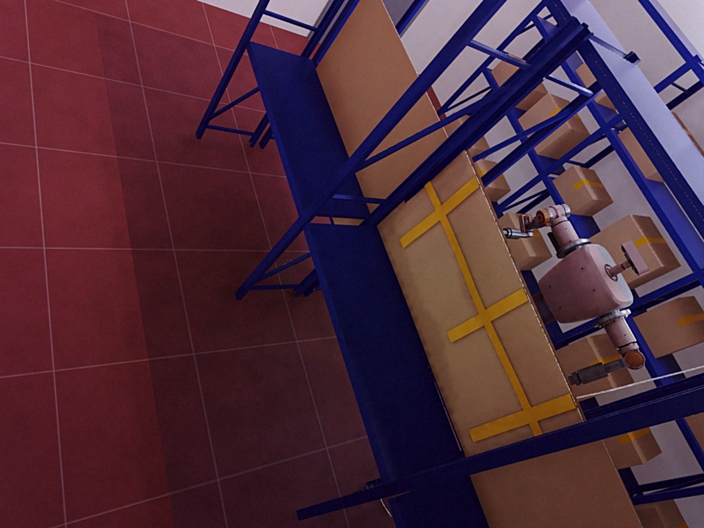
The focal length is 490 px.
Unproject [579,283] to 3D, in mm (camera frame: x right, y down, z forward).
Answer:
(1045, 90, 2261)

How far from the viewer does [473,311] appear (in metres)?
2.017

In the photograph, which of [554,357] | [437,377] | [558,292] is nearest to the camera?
[554,357]

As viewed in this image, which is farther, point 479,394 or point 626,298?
point 626,298

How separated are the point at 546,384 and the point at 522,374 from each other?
0.101 metres

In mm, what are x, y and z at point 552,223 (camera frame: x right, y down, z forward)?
(990, -200, 2431)

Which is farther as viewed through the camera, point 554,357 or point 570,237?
point 570,237

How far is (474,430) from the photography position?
79.05 inches

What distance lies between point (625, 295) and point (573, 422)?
813mm

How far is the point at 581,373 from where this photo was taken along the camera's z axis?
218.9 cm

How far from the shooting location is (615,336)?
2.196 metres

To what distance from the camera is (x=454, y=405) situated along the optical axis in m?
2.090

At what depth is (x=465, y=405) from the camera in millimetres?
2048

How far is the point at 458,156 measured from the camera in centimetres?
207.2

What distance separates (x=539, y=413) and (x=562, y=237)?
95.9 cm

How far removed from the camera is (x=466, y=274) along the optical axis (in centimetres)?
203.8

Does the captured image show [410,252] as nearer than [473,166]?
No

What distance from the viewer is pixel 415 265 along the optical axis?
2.266 meters

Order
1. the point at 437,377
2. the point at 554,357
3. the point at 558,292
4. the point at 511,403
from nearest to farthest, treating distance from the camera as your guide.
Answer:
the point at 554,357
the point at 511,403
the point at 437,377
the point at 558,292

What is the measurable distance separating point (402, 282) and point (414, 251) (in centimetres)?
16.5

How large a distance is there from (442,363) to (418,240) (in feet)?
1.829

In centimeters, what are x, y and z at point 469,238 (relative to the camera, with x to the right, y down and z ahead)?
(48.5, -10.6, 203.1)

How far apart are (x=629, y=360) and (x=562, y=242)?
0.610 m
